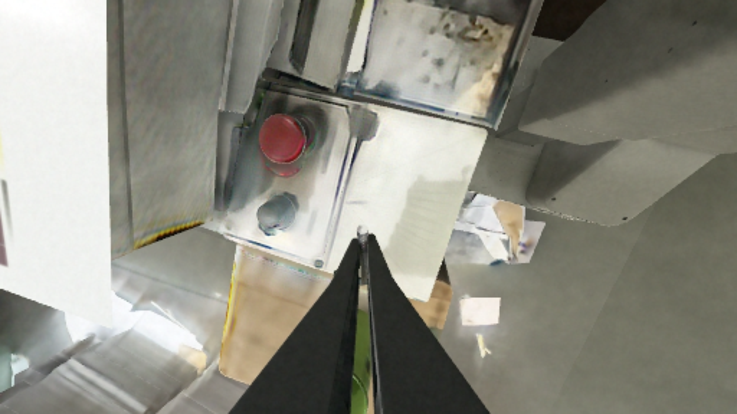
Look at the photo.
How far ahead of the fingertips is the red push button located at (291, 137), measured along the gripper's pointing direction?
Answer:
8.9 centimetres.
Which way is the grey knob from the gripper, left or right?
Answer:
Left.
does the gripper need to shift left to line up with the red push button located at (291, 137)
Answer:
Yep.
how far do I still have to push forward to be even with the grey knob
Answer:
6.6 centimetres.
